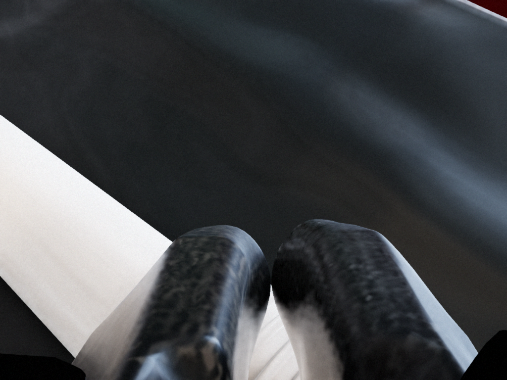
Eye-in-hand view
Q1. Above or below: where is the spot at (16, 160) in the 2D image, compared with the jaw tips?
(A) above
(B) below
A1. A

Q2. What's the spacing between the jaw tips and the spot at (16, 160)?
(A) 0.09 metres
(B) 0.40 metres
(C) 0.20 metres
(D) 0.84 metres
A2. A

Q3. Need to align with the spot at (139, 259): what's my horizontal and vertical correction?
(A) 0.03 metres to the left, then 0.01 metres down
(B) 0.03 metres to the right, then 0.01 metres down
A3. A

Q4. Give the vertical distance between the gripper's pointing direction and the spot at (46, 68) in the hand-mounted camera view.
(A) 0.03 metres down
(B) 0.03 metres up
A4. B

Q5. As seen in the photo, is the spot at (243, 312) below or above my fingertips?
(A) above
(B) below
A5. B

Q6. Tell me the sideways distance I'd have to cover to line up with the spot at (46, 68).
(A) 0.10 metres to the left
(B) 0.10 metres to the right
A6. A

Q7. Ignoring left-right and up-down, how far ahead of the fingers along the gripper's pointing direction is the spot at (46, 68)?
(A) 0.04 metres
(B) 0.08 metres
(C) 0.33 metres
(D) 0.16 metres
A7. D

